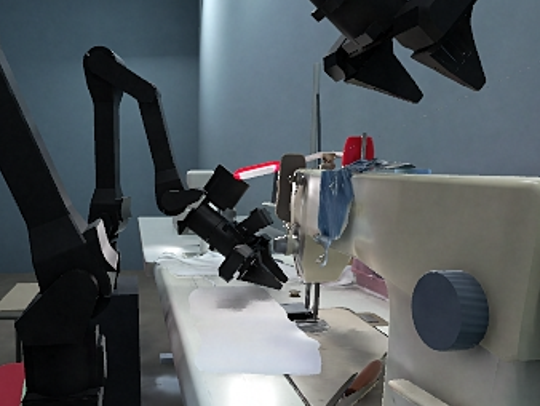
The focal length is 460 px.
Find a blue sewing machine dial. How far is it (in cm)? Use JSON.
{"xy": [446, 309], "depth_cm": 27.3}
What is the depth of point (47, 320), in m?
0.373
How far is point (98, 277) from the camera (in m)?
0.380
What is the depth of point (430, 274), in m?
0.287
